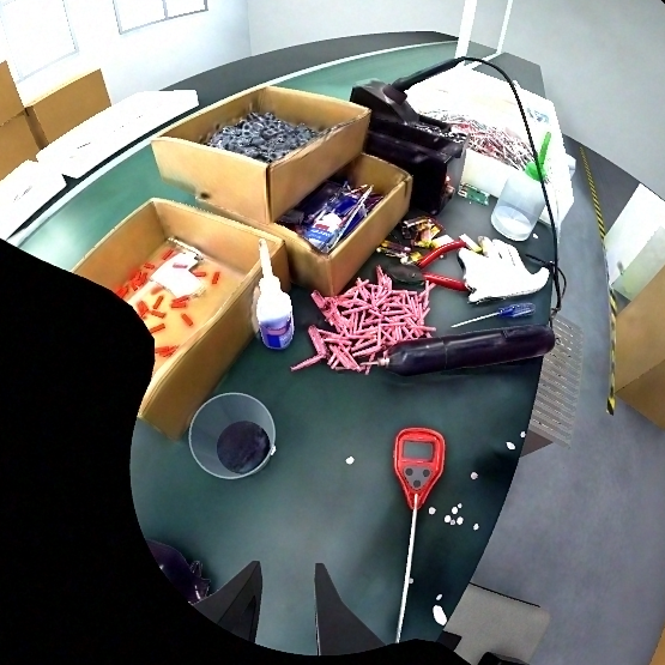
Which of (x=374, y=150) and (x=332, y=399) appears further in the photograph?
(x=374, y=150)

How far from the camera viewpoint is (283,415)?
0.28m

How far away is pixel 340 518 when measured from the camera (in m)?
0.23

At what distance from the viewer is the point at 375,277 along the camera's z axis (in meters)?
0.37

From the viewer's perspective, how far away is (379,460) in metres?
0.26

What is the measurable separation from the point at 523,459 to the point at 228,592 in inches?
46.89

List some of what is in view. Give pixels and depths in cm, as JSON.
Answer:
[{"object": "red thermometer shell", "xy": [423, 440], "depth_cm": 26.6}, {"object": "clear plastic cup", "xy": [224, 419], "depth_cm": 25.8}, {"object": "cardboard box", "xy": [225, 187], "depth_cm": 30.3}]

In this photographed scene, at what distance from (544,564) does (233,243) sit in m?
1.27

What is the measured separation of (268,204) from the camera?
0.29 meters

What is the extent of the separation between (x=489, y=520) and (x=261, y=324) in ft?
0.86

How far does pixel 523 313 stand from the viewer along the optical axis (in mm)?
338

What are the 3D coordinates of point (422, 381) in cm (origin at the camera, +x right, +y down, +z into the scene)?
(8.4, 4.6, 30.0)

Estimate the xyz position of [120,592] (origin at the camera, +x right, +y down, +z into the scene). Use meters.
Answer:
(-0.011, 0.013, 0.011)

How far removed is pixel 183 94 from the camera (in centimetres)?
66.5

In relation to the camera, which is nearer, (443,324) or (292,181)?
(292,181)

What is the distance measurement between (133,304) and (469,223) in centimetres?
45.4

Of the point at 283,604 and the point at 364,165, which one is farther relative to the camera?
the point at 364,165

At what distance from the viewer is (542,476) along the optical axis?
0.93 metres
